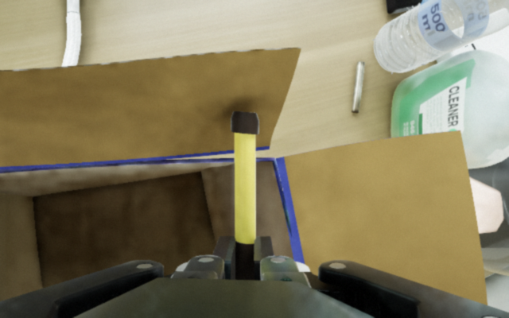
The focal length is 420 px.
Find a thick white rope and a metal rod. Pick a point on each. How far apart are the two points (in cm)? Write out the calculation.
Thick white rope: pixel (75, 20), depth ≈ 39.9 cm
Metal rod: pixel (358, 96), depth ≈ 49.8 cm
Difference across the image ≈ 29.7 cm
Depth difference = 49.8 − 39.9 = 9.9 cm
Straight-line distance = √(difference across the image² + depth difference²) = √(29.7² + 9.9²) = 31.3 cm
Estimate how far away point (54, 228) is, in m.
0.387
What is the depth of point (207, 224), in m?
0.427
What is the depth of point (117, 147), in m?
0.181
